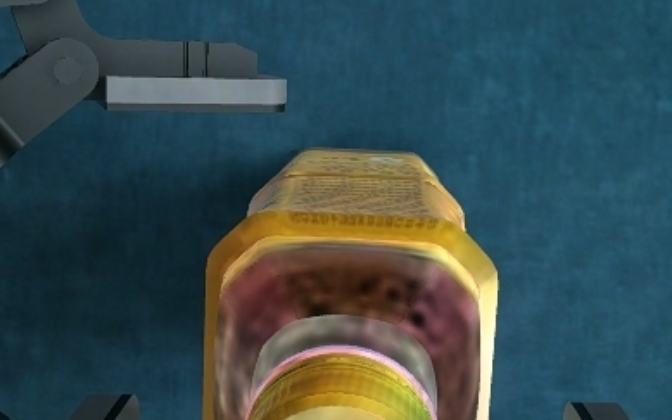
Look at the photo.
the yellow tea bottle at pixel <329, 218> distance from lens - 0.196 m.
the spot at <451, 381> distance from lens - 0.178 m.
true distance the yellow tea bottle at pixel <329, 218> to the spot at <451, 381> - 0.042 m.
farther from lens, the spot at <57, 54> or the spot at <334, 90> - The spot at <334, 90>.
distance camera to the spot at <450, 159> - 0.332 m.
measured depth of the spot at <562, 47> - 0.325 m.
